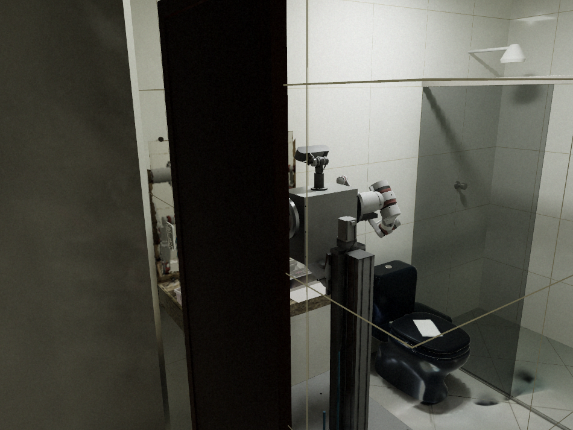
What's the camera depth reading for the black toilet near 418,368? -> 2.69 m
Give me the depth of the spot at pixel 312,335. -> 2.91 m
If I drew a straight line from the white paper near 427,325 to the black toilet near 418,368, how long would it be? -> 0.27 m
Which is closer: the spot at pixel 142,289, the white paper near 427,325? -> The spot at pixel 142,289
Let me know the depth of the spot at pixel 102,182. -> 1.98 m
